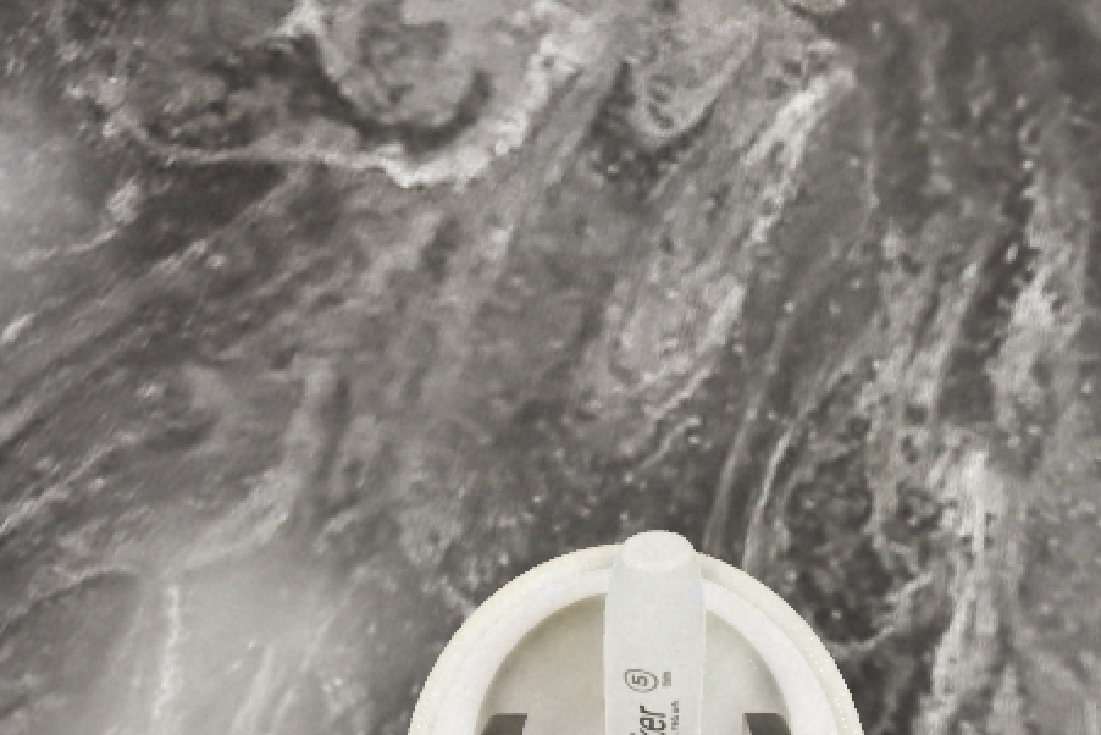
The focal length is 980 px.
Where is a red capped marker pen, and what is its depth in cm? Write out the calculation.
Location: (635, 655)
Edge pixels: (606, 687), (703, 687)
Span in pixels = 703 - 606 = 97 px
True span ≈ 2.0 cm
Depth = focal length * true span / span in pixels = 980 * 2.0 / 97 = 20.2 cm
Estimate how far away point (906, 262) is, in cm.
33.2
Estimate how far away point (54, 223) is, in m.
0.34
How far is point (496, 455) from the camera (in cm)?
31.2
